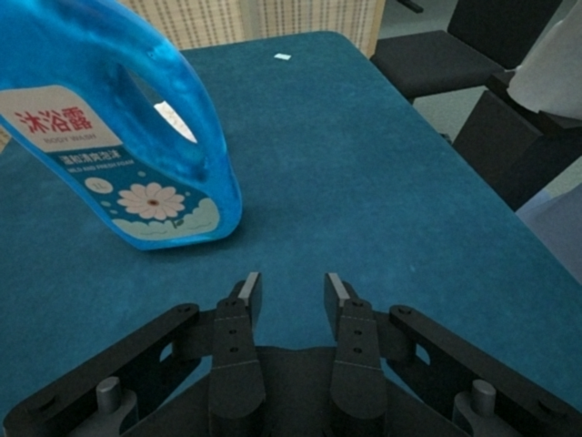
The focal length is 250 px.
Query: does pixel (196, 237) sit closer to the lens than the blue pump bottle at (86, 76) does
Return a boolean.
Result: false
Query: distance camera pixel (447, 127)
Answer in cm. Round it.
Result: Roughly 155cm from the viewpoint.
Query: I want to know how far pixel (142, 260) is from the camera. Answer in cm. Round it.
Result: The depth is 29cm.
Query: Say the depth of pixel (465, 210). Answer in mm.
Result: Around 312mm.
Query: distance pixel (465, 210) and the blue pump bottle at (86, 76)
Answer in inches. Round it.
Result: It comes to 15in.
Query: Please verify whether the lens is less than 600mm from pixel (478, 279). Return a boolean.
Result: true
